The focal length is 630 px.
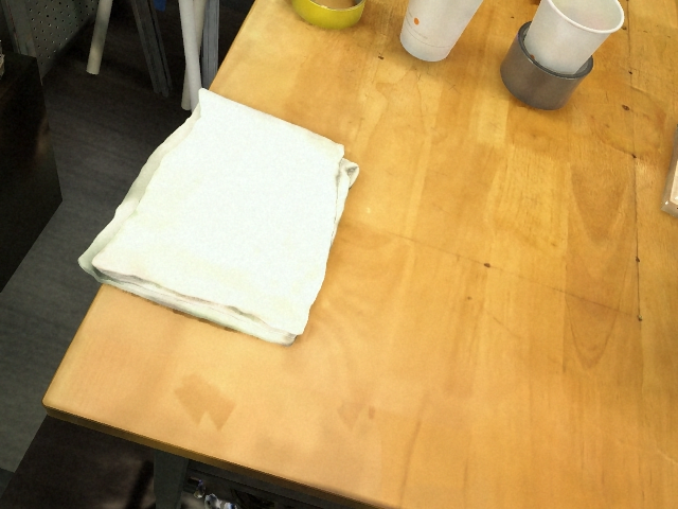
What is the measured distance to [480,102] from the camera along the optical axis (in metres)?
0.69

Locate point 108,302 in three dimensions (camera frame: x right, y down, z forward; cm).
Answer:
(-17.3, 3.6, 47.3)

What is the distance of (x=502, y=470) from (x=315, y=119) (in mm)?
360

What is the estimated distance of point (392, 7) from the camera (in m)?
0.74

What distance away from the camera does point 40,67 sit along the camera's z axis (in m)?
1.48

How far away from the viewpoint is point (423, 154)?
628 millimetres

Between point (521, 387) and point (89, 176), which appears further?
point (89, 176)

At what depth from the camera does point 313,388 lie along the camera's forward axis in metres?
0.47

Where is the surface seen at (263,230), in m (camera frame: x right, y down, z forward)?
(-0.062, -0.020, 0.518)

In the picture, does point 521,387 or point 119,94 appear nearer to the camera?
point 521,387

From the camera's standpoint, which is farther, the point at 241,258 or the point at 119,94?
the point at 119,94

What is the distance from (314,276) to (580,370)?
243mm

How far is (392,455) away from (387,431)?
0.059 feet

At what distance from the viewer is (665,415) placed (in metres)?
0.54

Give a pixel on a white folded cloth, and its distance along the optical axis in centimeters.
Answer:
(215,206), 51.9 centimeters

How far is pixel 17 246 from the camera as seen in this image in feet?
4.25

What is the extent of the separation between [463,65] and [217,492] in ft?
2.98

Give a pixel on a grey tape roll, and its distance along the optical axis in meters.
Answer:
(522, 79), 0.686 meters

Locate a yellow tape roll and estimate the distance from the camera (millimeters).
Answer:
[303,7], 681 millimeters

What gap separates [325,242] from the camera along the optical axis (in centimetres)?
52.9
